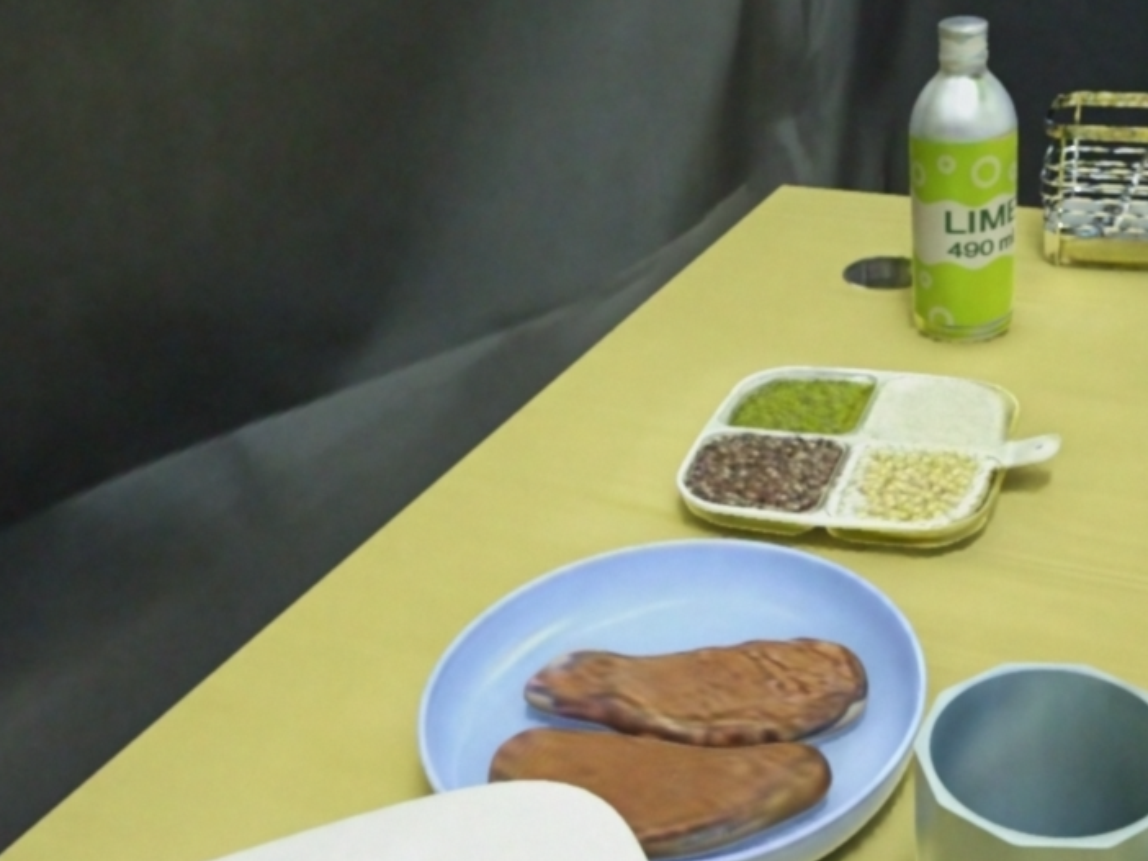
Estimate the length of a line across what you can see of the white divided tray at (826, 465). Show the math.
True span: about 17.3 cm
Edges: (695, 442), (1007, 468)
Span in pixels = sqrt((1007 - 695)^2 + (468 - 442)^2) = 313 px
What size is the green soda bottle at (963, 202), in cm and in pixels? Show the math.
True span: about 17.0 cm
Edges: (963, 65), (963, 341)
Span in pixels = 341 - 65 = 276 px
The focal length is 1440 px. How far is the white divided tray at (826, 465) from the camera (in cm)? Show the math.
Distance = focal length * true span / span in pixels = 1440 * 17.3 / 313 = 79.6 cm
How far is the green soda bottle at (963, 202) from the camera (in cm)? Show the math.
Distance = focal length * true span / span in pixels = 1440 * 17.0 / 276 = 88.7 cm
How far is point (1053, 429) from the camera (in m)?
0.817
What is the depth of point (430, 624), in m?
0.697
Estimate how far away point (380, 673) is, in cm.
66.7
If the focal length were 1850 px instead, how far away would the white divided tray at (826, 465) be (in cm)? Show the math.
Distance = focal length * true span / span in pixels = 1850 * 17.3 / 313 = 102.3 cm
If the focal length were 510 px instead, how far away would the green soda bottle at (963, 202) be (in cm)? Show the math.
Distance = focal length * true span / span in pixels = 510 * 17.0 / 276 = 31.4 cm
